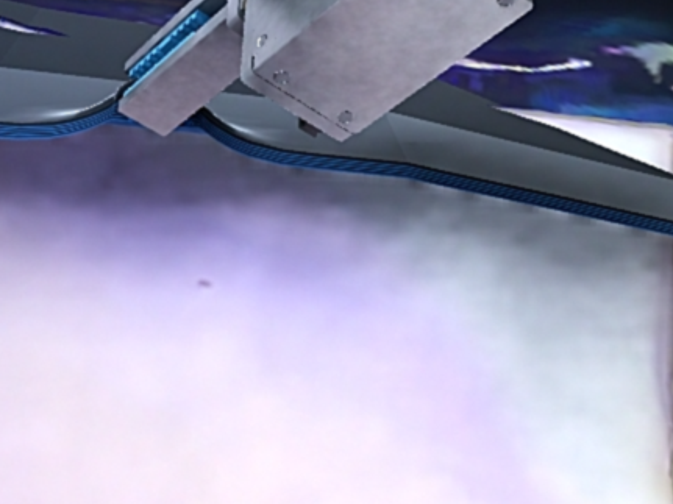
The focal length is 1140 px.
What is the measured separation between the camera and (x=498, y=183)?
0.493 m

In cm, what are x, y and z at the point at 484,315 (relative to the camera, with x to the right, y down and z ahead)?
(7.4, 3.2, 56.9)

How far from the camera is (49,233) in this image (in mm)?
556

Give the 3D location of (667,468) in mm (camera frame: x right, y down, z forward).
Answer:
(159, 104, 546)

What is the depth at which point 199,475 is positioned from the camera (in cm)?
50.1

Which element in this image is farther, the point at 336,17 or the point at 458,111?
the point at 458,111

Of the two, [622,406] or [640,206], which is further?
[622,406]

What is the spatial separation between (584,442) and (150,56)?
27.0cm

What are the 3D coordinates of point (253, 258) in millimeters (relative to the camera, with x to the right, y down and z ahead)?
(-41, 3, 564)

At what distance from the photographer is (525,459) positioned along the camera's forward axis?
1.725 feet

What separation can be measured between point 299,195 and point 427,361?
112 millimetres

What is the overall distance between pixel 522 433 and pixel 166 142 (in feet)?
0.773

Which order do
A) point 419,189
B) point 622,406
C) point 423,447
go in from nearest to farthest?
point 423,447 < point 622,406 < point 419,189

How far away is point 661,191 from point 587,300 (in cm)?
6.7

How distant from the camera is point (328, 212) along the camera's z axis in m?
0.587

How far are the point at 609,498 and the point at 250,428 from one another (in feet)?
0.548

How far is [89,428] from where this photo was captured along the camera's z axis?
503mm

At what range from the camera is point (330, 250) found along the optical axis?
573mm

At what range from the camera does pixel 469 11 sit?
328mm

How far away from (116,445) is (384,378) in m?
0.126

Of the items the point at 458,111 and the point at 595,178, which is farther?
the point at 458,111

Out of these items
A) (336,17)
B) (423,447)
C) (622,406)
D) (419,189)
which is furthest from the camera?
(419,189)

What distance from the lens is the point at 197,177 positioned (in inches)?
23.19
